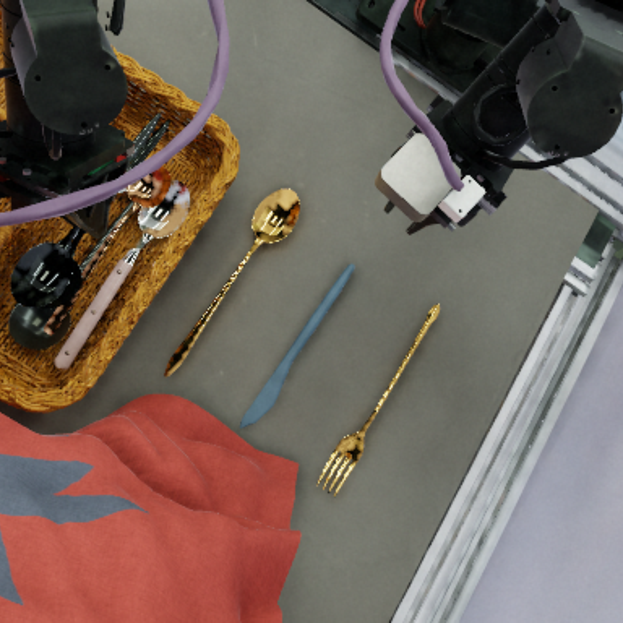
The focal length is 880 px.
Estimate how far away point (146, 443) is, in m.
0.640
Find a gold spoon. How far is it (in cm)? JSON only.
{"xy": [284, 203], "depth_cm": 83.6}
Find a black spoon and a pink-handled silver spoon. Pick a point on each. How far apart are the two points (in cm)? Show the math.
Black spoon: at (52, 274), depth ≈ 67.7 cm
Pink-handled silver spoon: at (171, 221), depth ≈ 79.5 cm
Offset in the image plane ≈ 8.3 cm
Depth offset = 79.5 - 67.7 = 11.8 cm
Total distance = sqrt(offset in the image plane^2 + depth offset^2) = sqrt(8.3^2 + 11.8^2) = 14.4 cm
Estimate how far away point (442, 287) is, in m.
0.872
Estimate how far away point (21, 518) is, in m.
0.525
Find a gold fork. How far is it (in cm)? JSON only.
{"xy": [354, 445], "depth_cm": 80.1}
